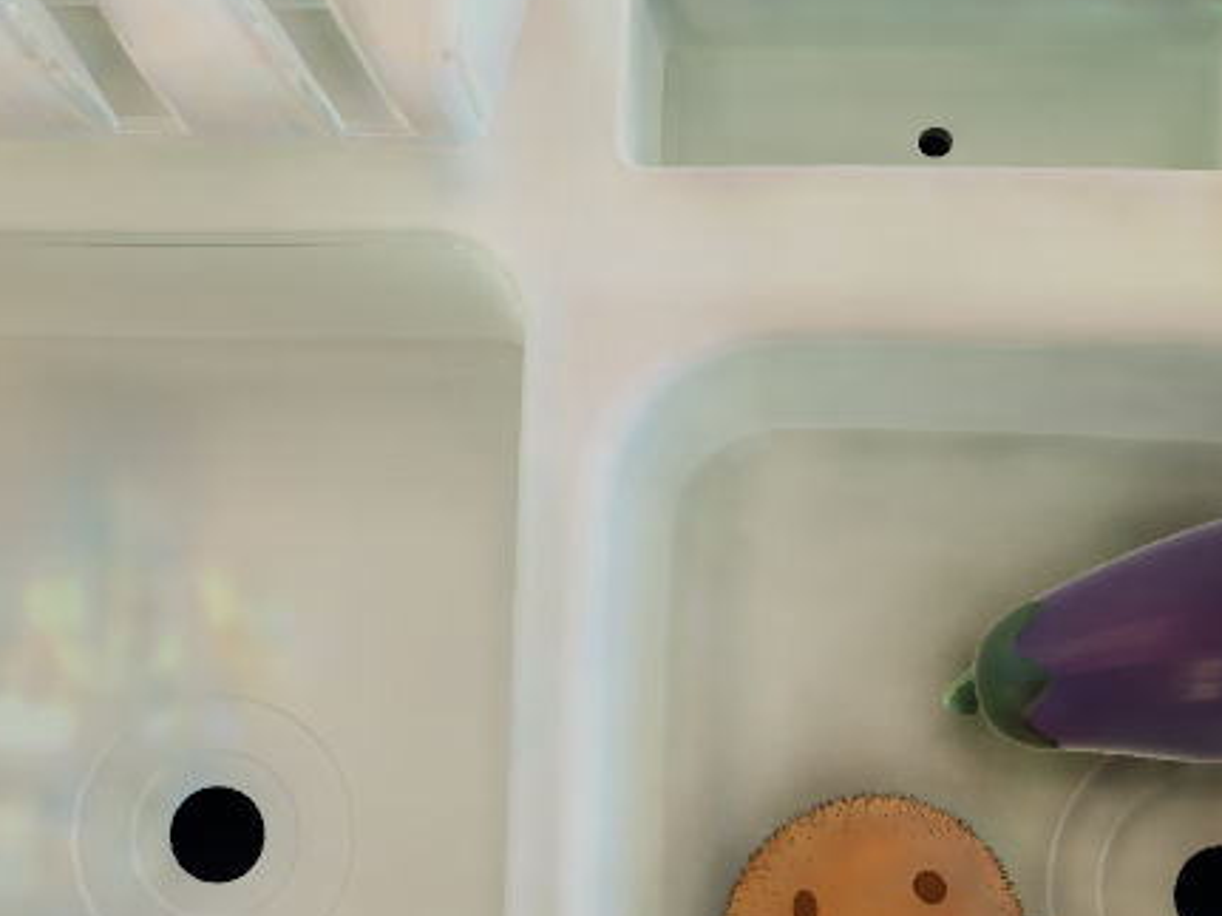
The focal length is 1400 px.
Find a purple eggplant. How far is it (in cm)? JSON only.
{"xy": [1220, 670], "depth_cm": 20.5}
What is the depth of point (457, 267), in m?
0.208
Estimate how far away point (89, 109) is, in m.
0.190
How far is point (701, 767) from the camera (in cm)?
24.0
